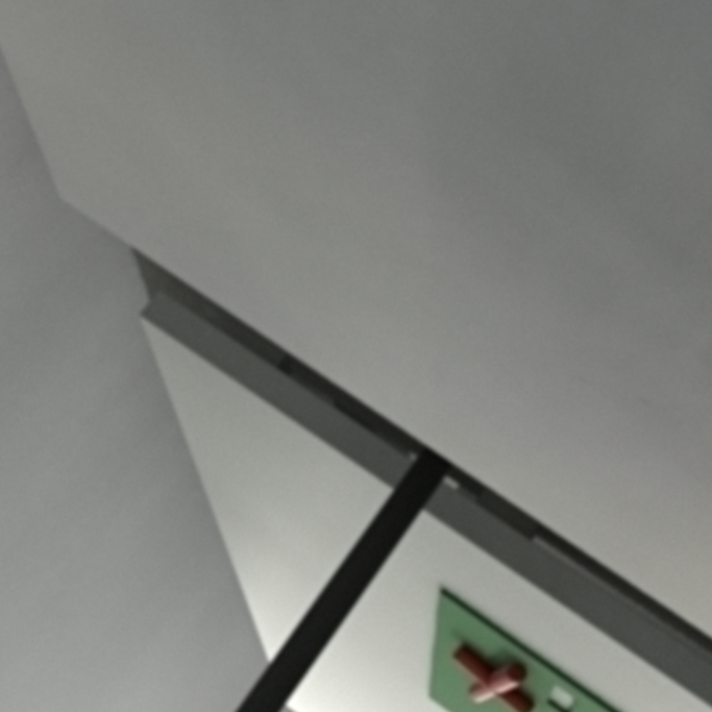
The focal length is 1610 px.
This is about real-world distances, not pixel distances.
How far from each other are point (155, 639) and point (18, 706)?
0.224m

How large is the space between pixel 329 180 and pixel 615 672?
0.384 m

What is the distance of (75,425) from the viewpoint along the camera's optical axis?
3.292 feet

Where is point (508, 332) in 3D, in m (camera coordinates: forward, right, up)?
(0.597, 0.056, 0.009)

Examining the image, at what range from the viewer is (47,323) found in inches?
35.15

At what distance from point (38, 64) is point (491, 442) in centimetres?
25.2

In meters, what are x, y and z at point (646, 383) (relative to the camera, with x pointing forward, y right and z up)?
(0.556, 0.100, -0.009)

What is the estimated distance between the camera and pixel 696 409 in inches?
21.53

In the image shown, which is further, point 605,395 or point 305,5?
point 605,395

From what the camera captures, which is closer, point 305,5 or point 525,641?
point 305,5

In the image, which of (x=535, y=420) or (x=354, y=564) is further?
(x=354, y=564)

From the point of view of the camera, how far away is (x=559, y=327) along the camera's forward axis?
566 millimetres

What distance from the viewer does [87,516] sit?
1.106 metres

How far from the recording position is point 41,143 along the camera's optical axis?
77.3cm

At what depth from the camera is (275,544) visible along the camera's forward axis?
115.5 centimetres

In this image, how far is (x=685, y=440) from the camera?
572mm

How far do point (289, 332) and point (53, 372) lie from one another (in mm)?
228
